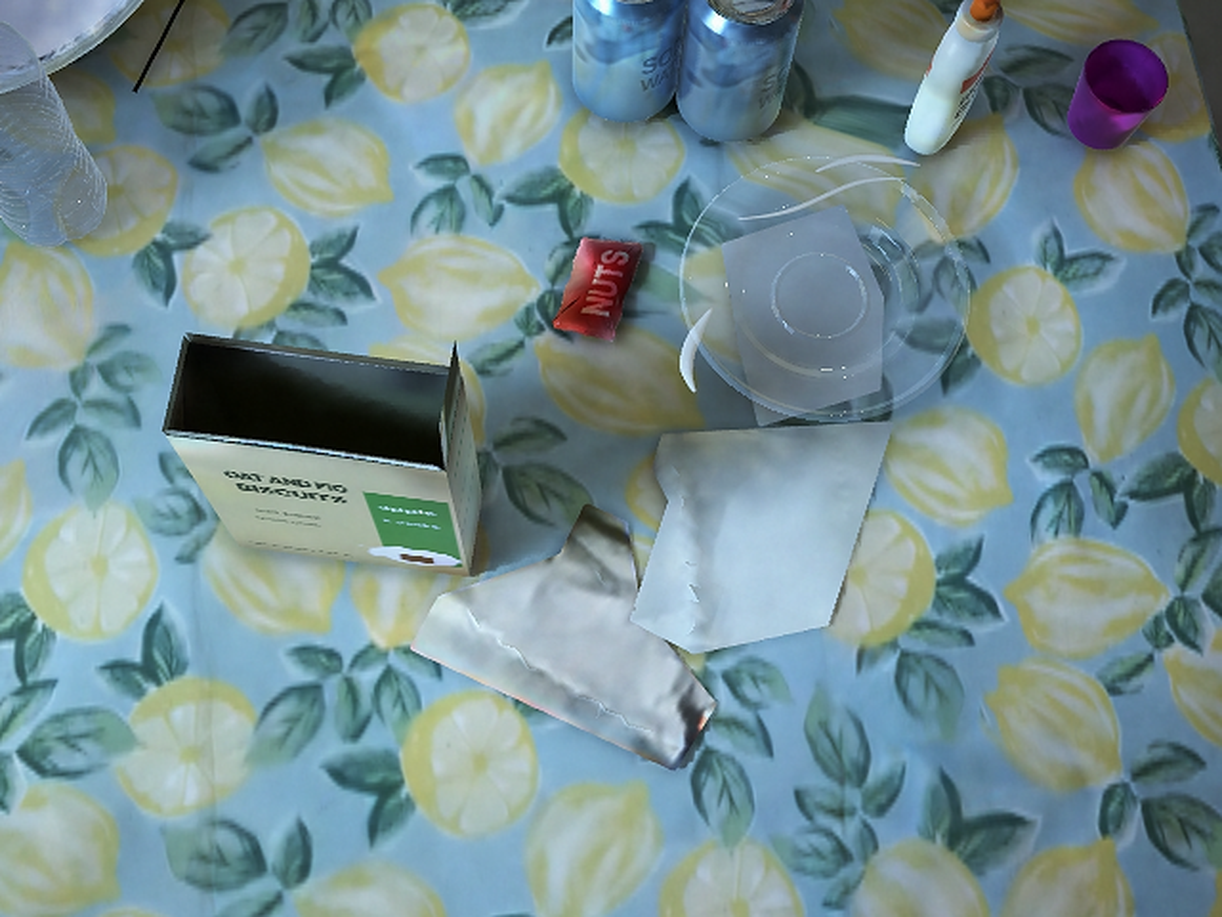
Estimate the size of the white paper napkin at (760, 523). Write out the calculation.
Actual size ≈ 12.9 cm
Edge pixels: (743, 643), (775, 428)
Size in the image = √((775 - 743)² + (643 - 428)²) = 217 px
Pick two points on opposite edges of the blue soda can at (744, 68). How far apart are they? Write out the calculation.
Actual size ≈ 6.4 cm
Edge pixels: (679, 60), (788, 74)
Size in the image = √((788 - 679)² + (74 - 60)²) = 110 px
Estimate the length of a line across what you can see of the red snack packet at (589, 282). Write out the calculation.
Actual size ≈ 3.3 cm
Edge pixels: (570, 277), (624, 294)
Size in the image = √((624 - 570)² + (294 - 277)²) = 57 px
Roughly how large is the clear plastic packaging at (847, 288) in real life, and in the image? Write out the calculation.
Actual size ≈ 17.1 cm
Edge pixels: (680, 288), (969, 288)
Size in the image = 969 - 680 = 289 px
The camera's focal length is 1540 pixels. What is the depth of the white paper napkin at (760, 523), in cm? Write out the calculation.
Depth = focal length × actual size / size in the image = 1540 × 12.9 / 217 = 91.5 cm
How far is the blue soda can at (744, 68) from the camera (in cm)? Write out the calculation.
Depth = focal length × actual size / size in the image = 1540 × 6.4 / 110 = 89.6 cm
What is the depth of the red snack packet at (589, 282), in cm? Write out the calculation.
Depth = focal length × actual size / size in the image = 1540 × 3.3 / 57 = 89.2 cm
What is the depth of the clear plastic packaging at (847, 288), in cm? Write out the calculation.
Depth = focal length × actual size / size in the image = 1540 × 17.1 / 289 = 91.1 cm
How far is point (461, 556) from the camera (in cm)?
82.6
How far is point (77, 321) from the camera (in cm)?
90.9
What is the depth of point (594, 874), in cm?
81.0
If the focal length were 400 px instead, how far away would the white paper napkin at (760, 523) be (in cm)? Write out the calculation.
Depth = focal length × actual size / size in the image = 400 × 12.9 / 217 = 23.8 cm
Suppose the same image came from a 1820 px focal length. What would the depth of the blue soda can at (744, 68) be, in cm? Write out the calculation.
Depth = focal length × actual size / size in the image = 1820 × 6.4 / 110 = 105.9 cm
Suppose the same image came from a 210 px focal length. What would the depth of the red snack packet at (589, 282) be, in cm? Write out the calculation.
Depth = focal length × actual size / size in the image = 210 × 3.3 / 57 = 12.2 cm
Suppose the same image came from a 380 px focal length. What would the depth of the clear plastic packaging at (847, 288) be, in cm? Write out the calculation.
Depth = focal length × actual size / size in the image = 380 × 17.1 / 289 = 22.5 cm
